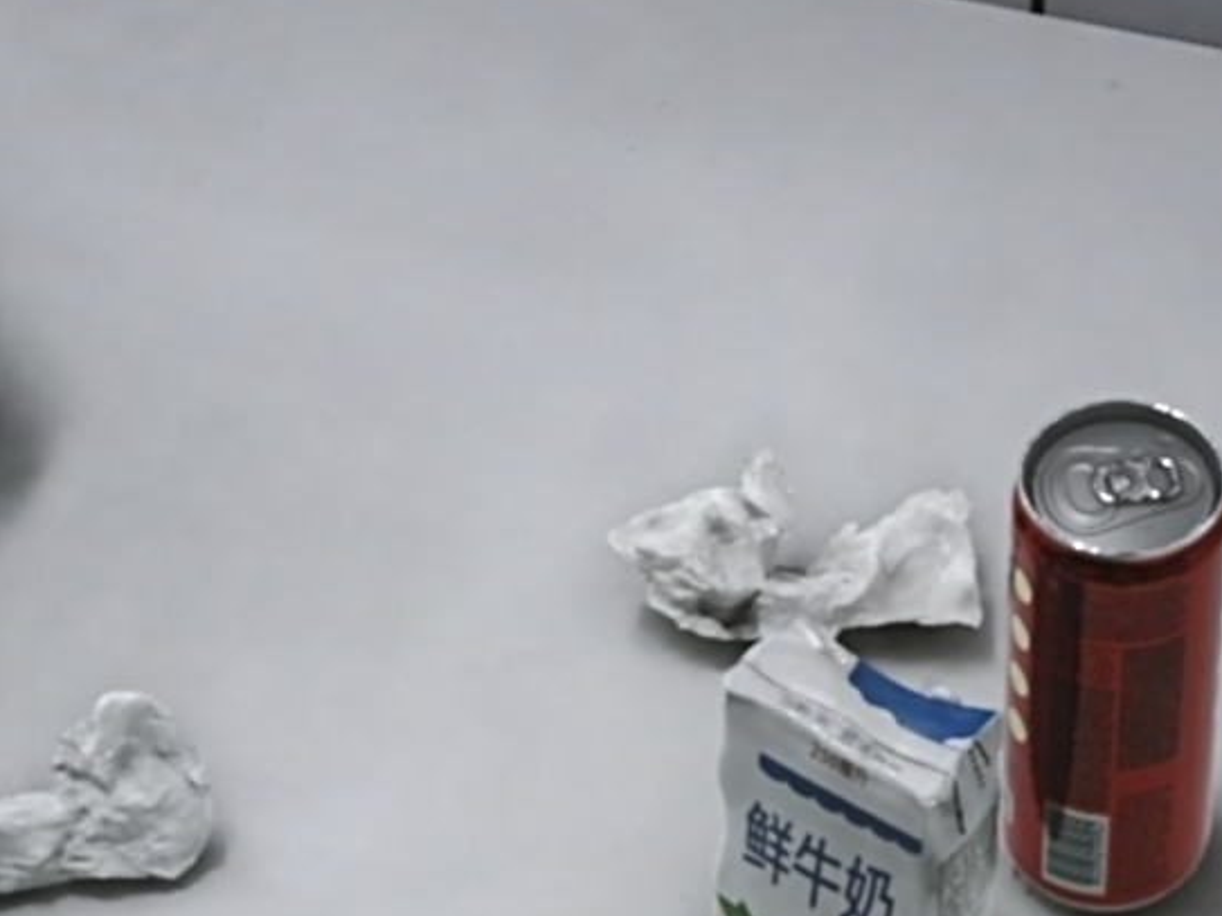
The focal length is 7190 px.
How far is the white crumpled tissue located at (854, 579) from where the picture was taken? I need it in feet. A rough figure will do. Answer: 6 ft.
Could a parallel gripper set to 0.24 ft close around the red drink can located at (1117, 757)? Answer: Yes.
